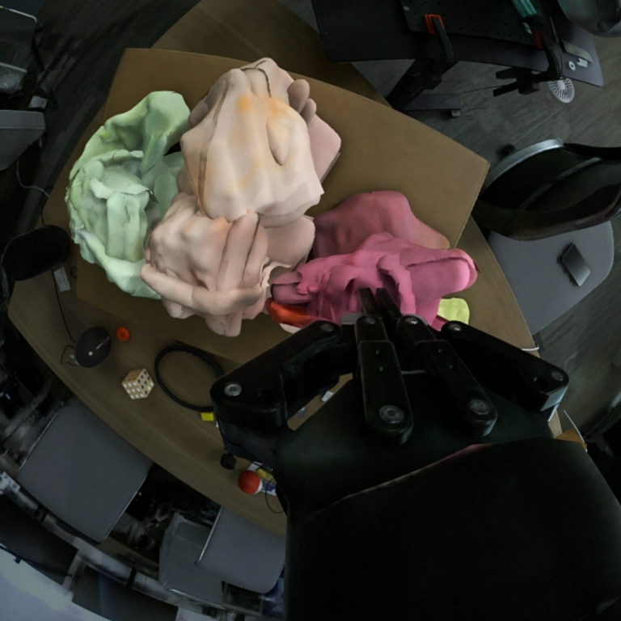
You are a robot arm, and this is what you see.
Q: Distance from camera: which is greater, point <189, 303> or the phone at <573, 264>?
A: The more distant is the phone at <573, 264>.
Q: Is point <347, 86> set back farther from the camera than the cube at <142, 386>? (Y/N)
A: N
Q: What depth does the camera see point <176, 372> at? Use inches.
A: Around 28.6 in.
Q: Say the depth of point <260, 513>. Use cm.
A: 99.9 cm, roughly.
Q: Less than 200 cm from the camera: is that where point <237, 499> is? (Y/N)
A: Y
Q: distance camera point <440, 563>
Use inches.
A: Point <440, 563> sits about 1.0 in away.
